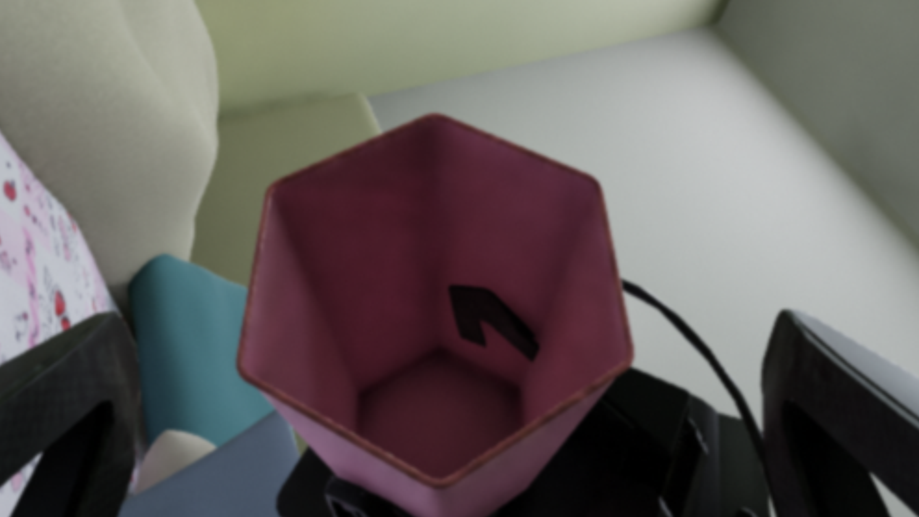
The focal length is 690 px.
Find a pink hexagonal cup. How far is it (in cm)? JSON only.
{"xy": [327, 310], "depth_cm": 16.7}
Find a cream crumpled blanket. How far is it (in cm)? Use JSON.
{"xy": [93, 102], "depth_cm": 90.1}
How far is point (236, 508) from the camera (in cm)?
82.9
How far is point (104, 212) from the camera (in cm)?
109.0
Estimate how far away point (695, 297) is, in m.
1.938
